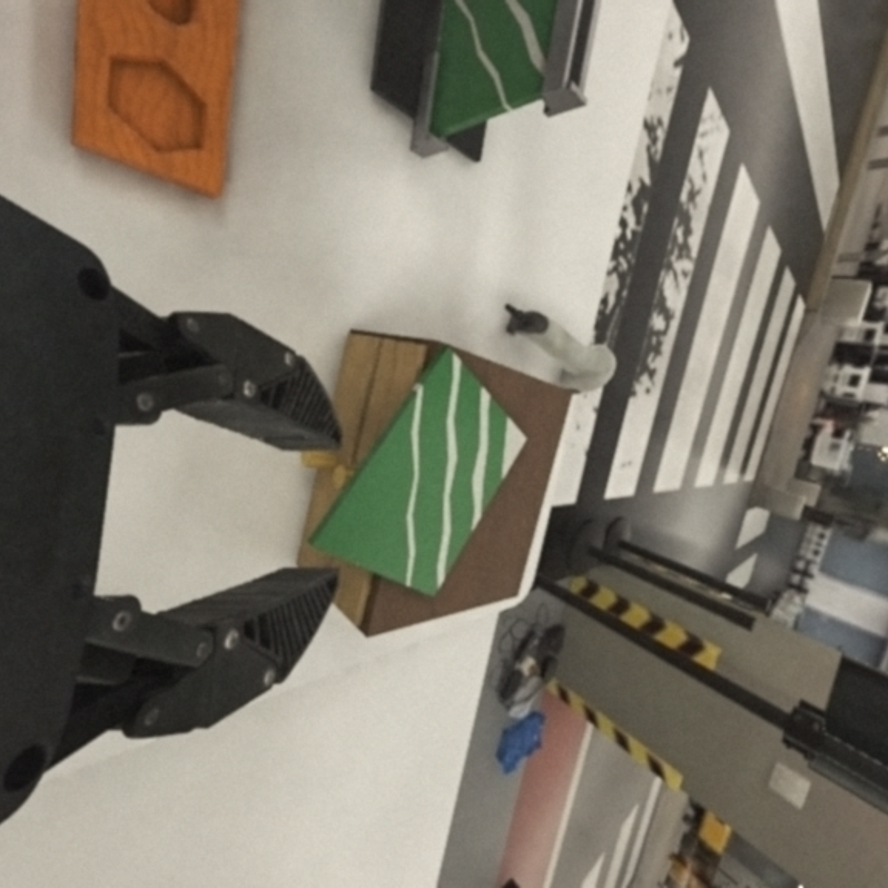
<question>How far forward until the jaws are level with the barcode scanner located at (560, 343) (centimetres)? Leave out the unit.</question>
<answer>28.6</answer>
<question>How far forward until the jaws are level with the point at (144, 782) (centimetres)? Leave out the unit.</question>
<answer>20.9</answer>
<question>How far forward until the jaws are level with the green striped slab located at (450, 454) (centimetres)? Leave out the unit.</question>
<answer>11.9</answer>
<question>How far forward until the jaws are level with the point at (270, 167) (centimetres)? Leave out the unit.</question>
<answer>6.8</answer>
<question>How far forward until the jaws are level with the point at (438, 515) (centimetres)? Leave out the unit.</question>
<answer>13.2</answer>
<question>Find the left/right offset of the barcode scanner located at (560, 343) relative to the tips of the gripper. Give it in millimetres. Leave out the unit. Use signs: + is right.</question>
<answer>+132</answer>
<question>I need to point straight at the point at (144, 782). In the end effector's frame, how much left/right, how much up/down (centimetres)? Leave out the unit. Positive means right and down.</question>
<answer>[-24.7, +23.9]</answer>
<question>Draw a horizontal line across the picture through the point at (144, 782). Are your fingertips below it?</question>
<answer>no</answer>
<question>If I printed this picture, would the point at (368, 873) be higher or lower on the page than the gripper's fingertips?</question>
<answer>lower</answer>
